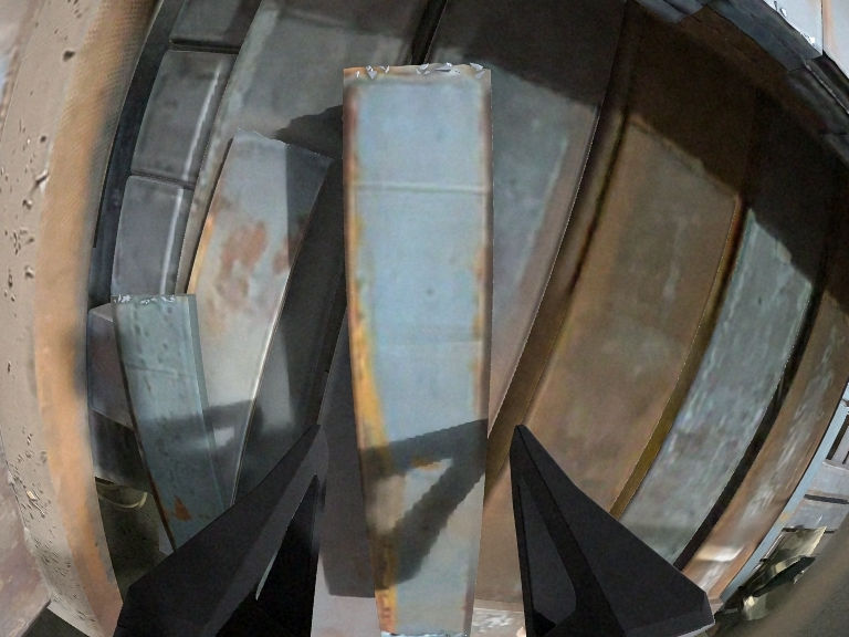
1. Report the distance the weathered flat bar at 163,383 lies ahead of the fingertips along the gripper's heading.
About 2.6cm.
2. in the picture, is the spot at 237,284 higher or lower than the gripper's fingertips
Higher.
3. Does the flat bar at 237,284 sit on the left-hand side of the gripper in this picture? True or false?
True.
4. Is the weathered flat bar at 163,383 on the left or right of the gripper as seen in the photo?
Left.
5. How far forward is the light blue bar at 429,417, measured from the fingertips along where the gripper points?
About 0.7cm.
